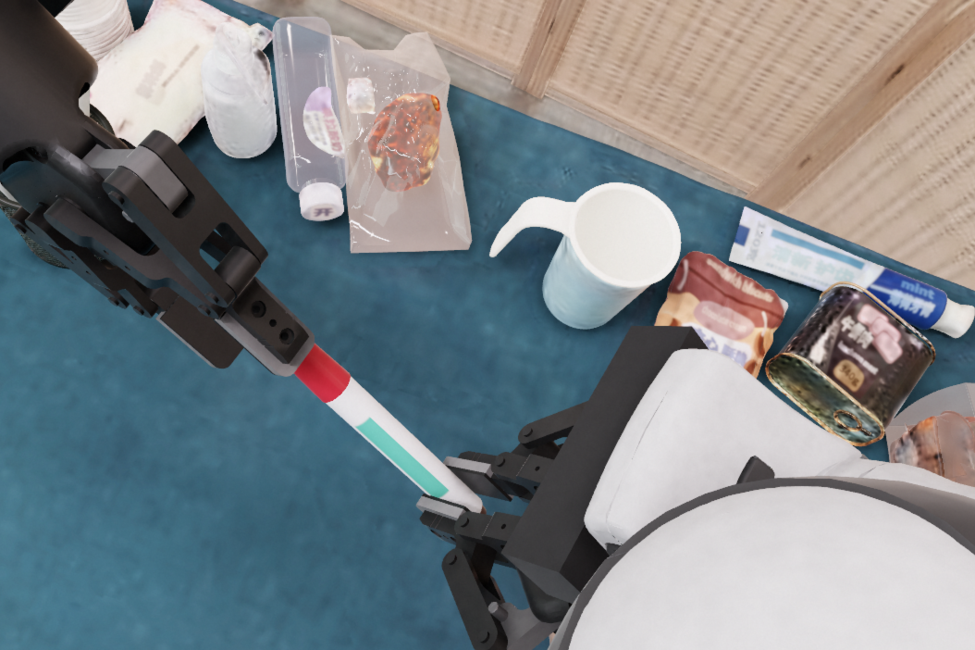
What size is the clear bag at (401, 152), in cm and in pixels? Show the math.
Real size ≈ 15.9 cm
Edges: (392, 50), (411, 251)
Size in the image = √((411 − 392)² + (251 − 50)²) = 202 px
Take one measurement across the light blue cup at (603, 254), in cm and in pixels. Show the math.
Real size ≈ 9.4 cm
Edges: (543, 197), (642, 291)
Size in the image = √((642 − 543)² + (291 − 197)²) = 137 px
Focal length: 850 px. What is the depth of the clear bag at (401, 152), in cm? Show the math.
Depth = focal length × real size ÷ size in the image = 850 × 15.9 ÷ 202 = 66.9 cm
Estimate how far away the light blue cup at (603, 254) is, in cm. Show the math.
Depth = focal length × real size ÷ size in the image = 850 × 9.4 ÷ 137 = 58.3 cm
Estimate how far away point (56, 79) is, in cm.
27.7
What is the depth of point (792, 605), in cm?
11.7
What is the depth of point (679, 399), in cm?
23.8
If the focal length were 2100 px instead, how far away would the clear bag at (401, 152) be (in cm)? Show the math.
Depth = focal length × real size ÷ size in the image = 2100 × 15.9 ÷ 202 = 165.3 cm
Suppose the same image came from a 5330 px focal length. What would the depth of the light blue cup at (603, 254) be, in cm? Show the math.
Depth = focal length × real size ÷ size in the image = 5330 × 9.4 ÷ 137 = 365.7 cm
